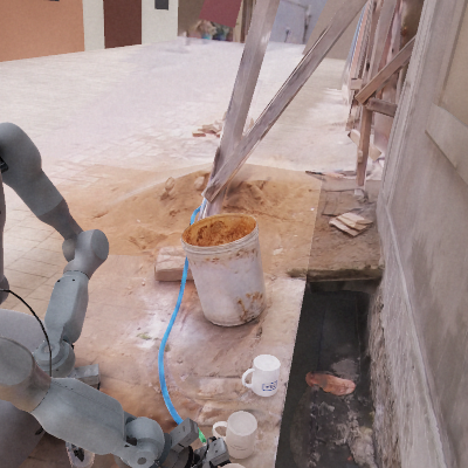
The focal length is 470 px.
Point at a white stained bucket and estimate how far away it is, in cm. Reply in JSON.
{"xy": [218, 262], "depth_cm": 171.8}
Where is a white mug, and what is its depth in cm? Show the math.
Location: (245, 429)
Endpoints: (228, 418), (253, 449)
Apparent size = √((253 − 228)² + (449 − 418)²) = 40 px
Real size ≈ 11.3 cm
Depth = focal length × real size / apparent size = 470 × 11.3 / 40 = 132.8 cm
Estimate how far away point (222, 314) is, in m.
1.840
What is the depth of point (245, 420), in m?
1.292
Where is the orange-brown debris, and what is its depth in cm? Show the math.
Location: (343, 382)
Endpoints: (306, 375), (355, 388)
Apparent size = √((355 − 306)² + (388 − 375)²) = 51 px
Real size ≈ 21.6 cm
Depth = focal length × real size / apparent size = 470 × 21.6 / 51 = 199.1 cm
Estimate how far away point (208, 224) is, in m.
1.966
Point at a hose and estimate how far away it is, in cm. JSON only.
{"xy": [172, 321], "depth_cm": 186.8}
